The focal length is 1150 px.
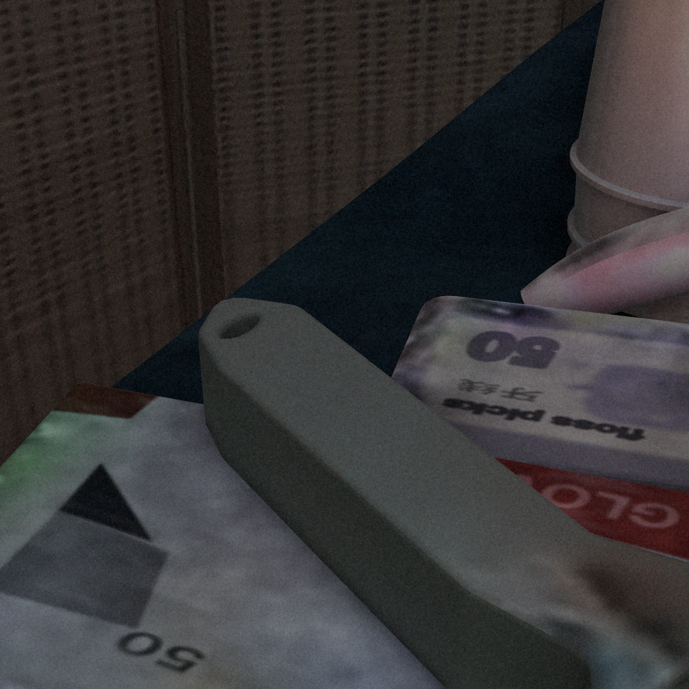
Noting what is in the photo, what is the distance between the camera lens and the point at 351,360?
20.6 cm

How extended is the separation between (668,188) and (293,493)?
0.499ft

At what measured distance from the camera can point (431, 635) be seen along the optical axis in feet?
0.54

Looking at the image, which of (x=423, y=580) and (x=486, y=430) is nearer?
(x=423, y=580)

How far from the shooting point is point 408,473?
17.6 cm

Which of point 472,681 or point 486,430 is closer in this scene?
point 472,681

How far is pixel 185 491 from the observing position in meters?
0.21

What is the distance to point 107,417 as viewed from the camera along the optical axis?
22.9cm

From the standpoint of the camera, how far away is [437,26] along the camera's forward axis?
135.6cm

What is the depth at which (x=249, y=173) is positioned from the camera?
136.1cm

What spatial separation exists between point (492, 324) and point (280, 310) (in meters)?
0.06

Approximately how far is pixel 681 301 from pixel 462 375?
3.63 inches

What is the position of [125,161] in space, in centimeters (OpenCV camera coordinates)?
(-23.4, -19.5, 123.4)

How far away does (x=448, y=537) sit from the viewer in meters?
0.16

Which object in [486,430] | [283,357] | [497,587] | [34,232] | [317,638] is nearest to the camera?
[497,587]

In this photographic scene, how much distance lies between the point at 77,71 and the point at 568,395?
0.99 m

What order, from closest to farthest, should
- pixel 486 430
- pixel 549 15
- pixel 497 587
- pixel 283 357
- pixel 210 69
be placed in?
1. pixel 497 587
2. pixel 283 357
3. pixel 486 430
4. pixel 210 69
5. pixel 549 15

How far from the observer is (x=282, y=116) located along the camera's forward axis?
1341mm

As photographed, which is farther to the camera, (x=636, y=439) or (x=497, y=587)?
(x=636, y=439)

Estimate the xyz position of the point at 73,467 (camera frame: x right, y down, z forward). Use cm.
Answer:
(-5.0, 2.3, 21.4)

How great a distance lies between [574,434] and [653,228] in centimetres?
7.6

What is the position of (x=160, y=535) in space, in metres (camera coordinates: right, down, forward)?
(-0.031, 0.033, 0.197)

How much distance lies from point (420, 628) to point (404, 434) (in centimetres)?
3.2
